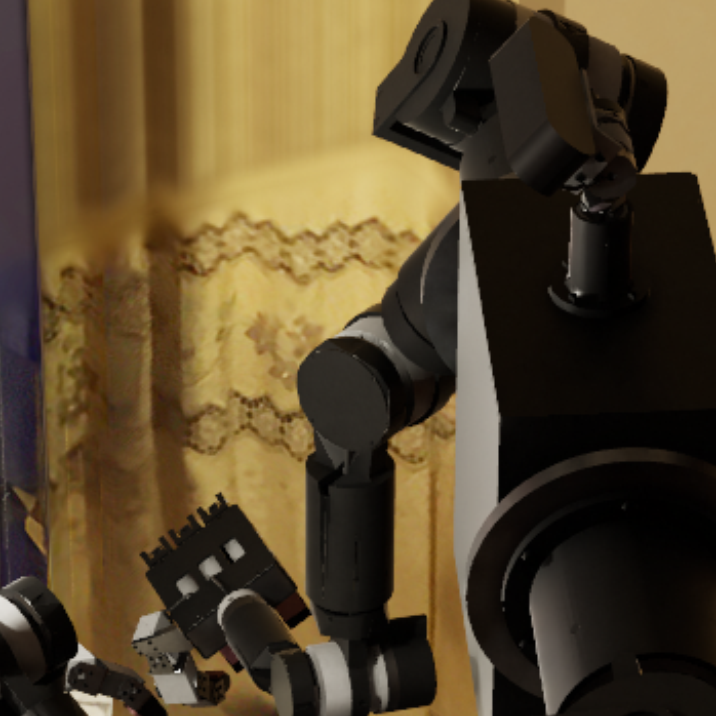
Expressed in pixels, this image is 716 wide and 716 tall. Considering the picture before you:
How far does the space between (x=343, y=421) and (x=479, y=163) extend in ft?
1.438

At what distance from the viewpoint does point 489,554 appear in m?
3.294

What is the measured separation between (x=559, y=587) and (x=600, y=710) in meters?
0.188

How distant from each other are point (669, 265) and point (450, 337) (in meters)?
0.256

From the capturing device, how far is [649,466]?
326.1 cm

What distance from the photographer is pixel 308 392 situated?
4075mm

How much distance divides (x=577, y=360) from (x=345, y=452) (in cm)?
77.4

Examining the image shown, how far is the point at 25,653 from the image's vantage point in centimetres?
338.8

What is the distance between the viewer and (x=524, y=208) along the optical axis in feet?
11.437

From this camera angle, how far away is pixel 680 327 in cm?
336.5

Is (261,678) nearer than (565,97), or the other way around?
(565,97)

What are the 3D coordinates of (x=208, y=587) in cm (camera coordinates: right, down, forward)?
(-13.5, 20.7, 435.3)

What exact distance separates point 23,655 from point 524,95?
530 millimetres

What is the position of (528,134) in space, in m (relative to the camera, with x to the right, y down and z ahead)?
(0.115, -0.150, 3.250)

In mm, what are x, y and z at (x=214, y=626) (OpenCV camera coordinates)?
(-129, 241, 4327)

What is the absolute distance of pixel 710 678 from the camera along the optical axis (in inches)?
125.17

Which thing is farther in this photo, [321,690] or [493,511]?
[321,690]

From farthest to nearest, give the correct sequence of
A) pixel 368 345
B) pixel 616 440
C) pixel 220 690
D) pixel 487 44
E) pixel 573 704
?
pixel 220 690 > pixel 368 345 > pixel 487 44 > pixel 616 440 > pixel 573 704

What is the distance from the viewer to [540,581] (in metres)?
3.283

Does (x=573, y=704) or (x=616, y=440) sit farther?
(x=616, y=440)

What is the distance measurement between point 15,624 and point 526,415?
15.74 inches

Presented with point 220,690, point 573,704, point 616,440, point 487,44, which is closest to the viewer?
point 573,704

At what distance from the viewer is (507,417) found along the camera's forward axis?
3.277 meters
